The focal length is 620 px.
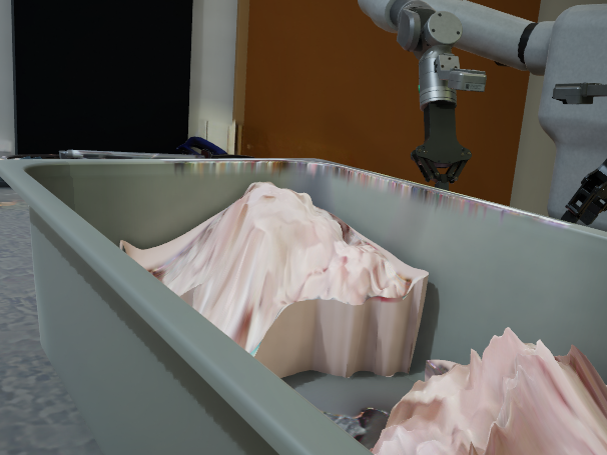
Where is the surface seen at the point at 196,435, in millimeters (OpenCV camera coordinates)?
(-41, 80, 239)

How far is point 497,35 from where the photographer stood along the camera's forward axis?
1.172 m

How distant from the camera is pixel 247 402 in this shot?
16.4cm

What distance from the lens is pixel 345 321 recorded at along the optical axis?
0.496 metres

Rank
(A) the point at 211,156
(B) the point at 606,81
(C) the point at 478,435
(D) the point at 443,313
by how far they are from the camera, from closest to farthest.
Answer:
(C) the point at 478,435 → (D) the point at 443,313 → (B) the point at 606,81 → (A) the point at 211,156

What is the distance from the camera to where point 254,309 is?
0.487 meters

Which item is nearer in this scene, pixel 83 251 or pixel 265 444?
pixel 265 444

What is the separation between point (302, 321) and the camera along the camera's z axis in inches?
19.51

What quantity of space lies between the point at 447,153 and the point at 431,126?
1.91 inches

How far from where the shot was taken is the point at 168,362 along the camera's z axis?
256 millimetres

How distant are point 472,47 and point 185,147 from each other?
2.679 ft

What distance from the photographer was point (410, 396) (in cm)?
36.4

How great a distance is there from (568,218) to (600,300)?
18.25 inches

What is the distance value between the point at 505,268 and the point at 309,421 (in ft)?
1.115

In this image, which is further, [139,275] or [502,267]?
[502,267]

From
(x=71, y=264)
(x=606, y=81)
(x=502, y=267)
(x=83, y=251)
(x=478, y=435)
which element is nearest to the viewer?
(x=83, y=251)

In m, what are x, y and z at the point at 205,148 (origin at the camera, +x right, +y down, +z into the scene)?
(-0.269, -0.218, 1.710)

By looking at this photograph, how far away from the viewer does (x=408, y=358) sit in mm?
524

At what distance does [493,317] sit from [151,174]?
1.041 ft

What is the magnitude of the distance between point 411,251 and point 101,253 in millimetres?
322

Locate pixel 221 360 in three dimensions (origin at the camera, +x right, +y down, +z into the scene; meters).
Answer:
(-0.024, 0.039, 0.184)

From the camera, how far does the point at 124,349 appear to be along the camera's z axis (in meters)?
0.305

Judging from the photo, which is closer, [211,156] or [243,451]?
[243,451]
